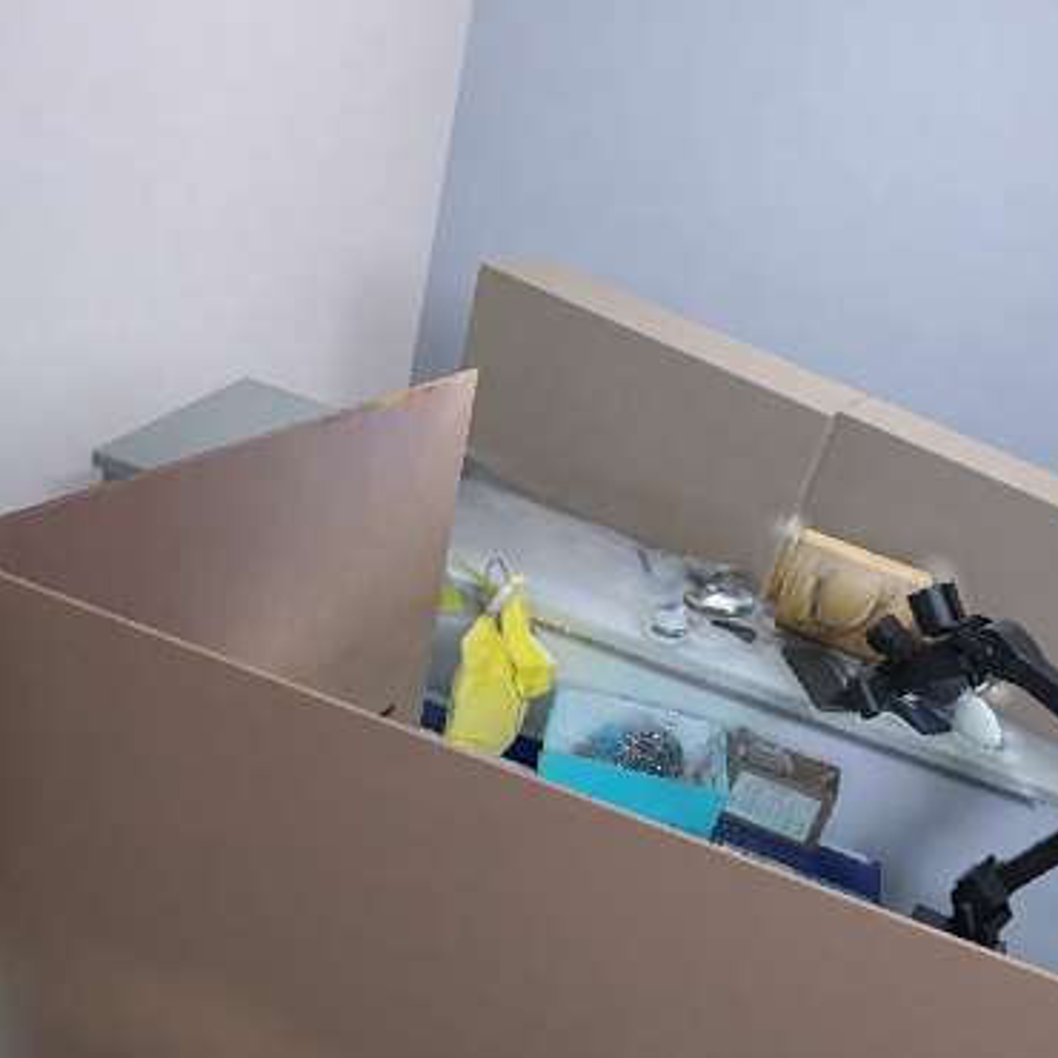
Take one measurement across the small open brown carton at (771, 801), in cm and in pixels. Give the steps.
Physical size ≈ 13.5 cm
Edge pixels: (760, 832), (792, 751)
Size in the image = √((792 - 760)² + (832 - 751)²) = 87 px
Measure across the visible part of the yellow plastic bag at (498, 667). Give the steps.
Physical size ≈ 13.6 cm
Edge pixels: (463, 644), (538, 694)
Size in the image = √((538 - 463)² + (694 - 644)²) = 90 px
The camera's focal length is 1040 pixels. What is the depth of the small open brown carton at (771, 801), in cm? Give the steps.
Depth = focal length × physical size / size in the image = 1040 × 13.5 / 87 = 161.4 cm
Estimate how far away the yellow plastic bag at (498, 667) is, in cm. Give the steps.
Depth = focal length × physical size / size in the image = 1040 × 13.6 / 90 = 157.2 cm
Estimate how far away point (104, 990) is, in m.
0.83
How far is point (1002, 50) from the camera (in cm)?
232.8
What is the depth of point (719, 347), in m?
1.81
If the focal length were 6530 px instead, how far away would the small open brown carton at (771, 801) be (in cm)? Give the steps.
Depth = focal length × physical size / size in the image = 6530 × 13.5 / 87 = 1013.3 cm
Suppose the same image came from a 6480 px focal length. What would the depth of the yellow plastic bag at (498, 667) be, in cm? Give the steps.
Depth = focal length × physical size / size in the image = 6480 × 13.6 / 90 = 979.2 cm
